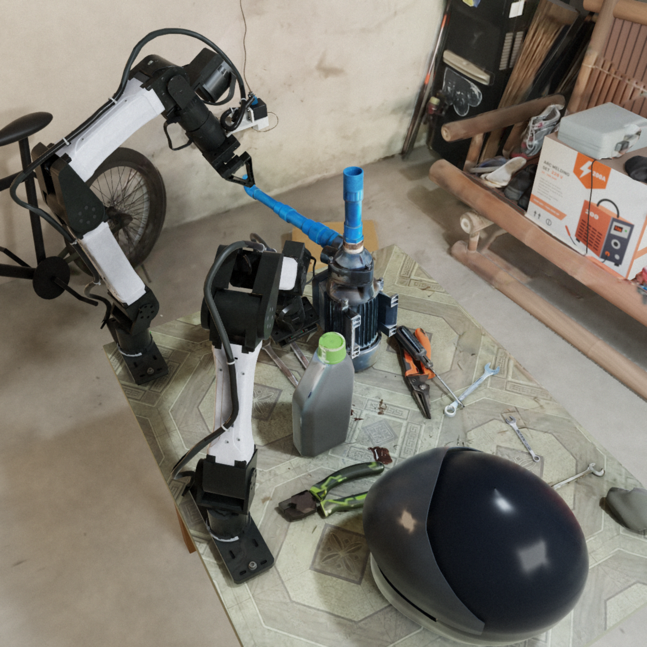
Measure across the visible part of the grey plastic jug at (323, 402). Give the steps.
Actual size ≈ 10.6 cm
Edge pixels: (291, 399), (351, 406)
Apparent size = sqrt((351 - 291)^2 + (406 - 399)^2) = 60 px
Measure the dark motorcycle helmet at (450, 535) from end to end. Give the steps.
Actual size ≈ 30.0 cm
Edge pixels: (367, 493), (579, 600)
Apparent size = sqrt((579 - 367)^2 + (600 - 493)^2) = 237 px
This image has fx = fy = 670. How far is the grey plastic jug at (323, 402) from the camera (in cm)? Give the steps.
Depth = focal length * actual size / apparent size = 670 * 10.6 / 60 = 118.4 cm
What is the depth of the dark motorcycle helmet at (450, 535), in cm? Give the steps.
Depth = focal length * actual size / apparent size = 670 * 30.0 / 237 = 84.8 cm
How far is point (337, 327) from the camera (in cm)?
128.6
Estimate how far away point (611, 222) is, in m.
2.174
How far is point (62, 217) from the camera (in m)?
1.078
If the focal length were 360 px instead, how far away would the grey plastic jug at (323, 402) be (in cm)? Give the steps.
Depth = focal length * actual size / apparent size = 360 * 10.6 / 60 = 63.6 cm
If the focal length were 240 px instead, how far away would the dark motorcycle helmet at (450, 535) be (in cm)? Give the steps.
Depth = focal length * actual size / apparent size = 240 * 30.0 / 237 = 30.4 cm
